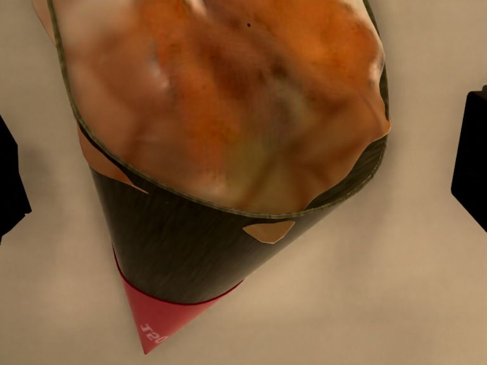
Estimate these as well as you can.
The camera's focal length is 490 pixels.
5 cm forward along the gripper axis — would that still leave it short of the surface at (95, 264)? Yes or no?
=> no
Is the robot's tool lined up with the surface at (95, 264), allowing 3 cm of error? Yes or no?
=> no
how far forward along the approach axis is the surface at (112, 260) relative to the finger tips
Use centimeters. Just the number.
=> 3.2
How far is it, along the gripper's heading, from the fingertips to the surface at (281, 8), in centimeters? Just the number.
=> 0.8
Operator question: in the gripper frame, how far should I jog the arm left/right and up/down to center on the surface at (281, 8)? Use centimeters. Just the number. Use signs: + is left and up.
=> [-0.8, 2.3]
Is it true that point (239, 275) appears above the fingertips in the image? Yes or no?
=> no
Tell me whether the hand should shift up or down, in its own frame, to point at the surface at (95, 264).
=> down
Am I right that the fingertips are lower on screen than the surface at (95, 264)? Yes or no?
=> no
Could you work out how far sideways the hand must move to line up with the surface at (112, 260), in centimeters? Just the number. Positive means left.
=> 3.4
